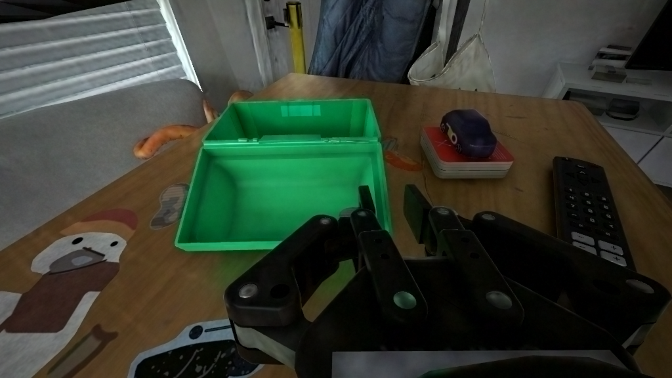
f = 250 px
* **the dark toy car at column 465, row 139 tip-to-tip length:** 6 cm
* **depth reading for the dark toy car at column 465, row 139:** 23 cm
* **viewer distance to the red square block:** 24 cm
